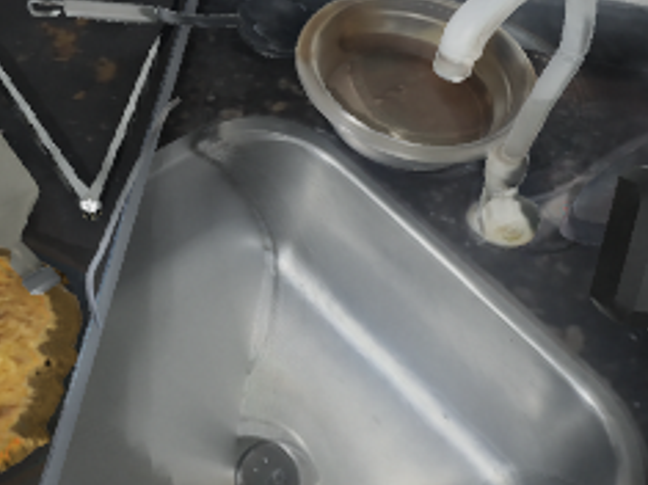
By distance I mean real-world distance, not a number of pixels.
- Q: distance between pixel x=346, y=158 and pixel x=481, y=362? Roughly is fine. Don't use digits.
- Twenty-three centimetres
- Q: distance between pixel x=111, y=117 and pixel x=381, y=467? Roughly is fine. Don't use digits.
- Forty-two centimetres
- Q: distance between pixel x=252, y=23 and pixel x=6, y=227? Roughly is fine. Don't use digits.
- Thirty-six centimetres
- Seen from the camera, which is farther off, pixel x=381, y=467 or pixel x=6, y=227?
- Pixel x=381, y=467
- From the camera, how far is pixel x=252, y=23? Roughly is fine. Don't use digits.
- Eighty-four centimetres
